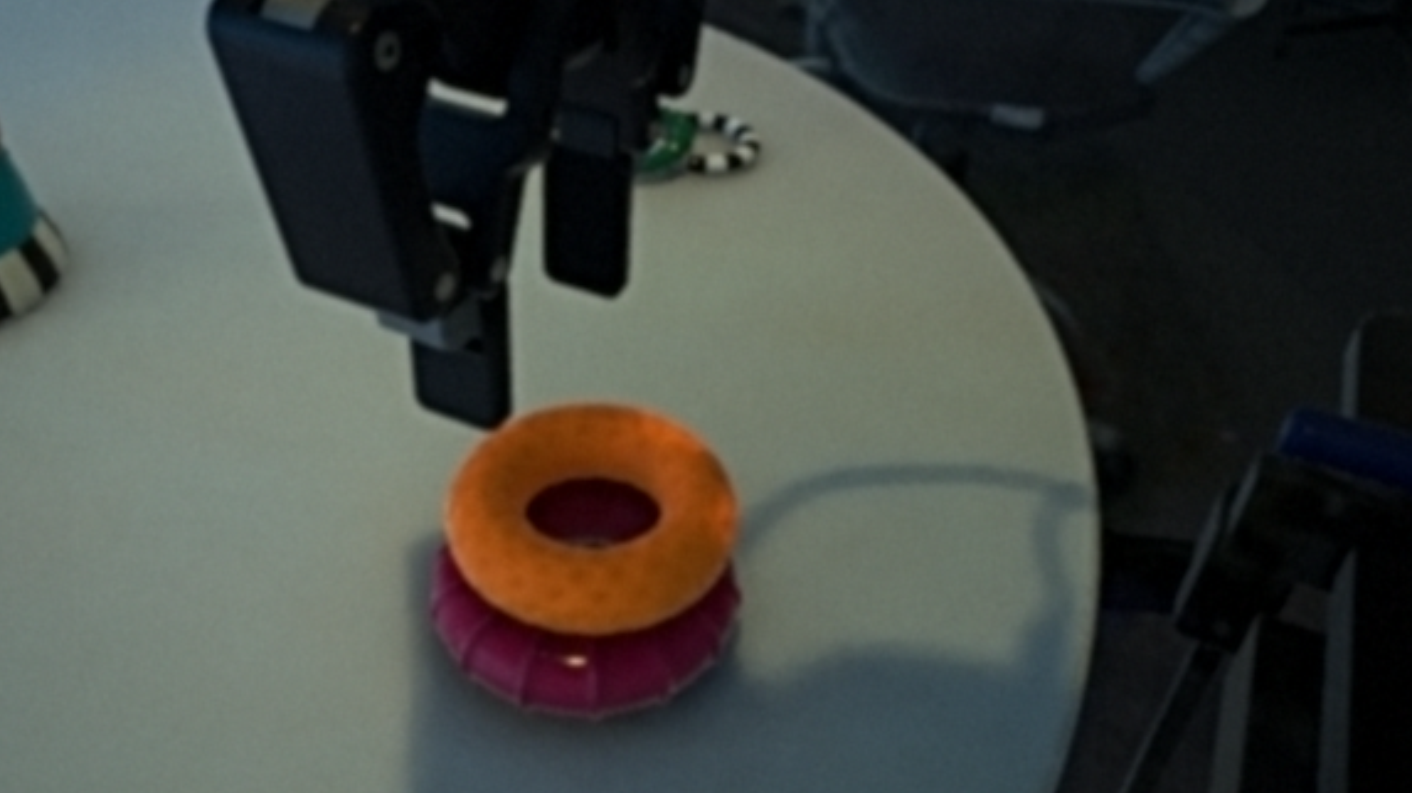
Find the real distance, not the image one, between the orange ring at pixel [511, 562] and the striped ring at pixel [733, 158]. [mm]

330 millimetres

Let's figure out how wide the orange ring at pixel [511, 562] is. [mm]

86 millimetres

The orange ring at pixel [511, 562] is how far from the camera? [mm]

336 millimetres

